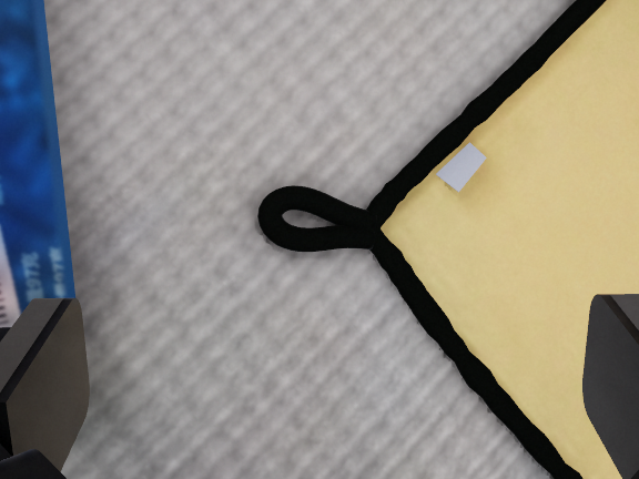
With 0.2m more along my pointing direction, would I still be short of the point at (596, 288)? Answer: no
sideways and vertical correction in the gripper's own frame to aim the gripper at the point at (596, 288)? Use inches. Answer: It's 4.0in right and 2.3in down in the gripper's frame.
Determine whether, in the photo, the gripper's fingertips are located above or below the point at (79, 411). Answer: The gripper's fingertips appear above the point at (79, 411) in the photo.
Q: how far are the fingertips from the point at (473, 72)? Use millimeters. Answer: About 198mm.
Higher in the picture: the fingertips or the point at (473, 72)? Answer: In the picture, the point at (473, 72) appears higher than the fingertips.
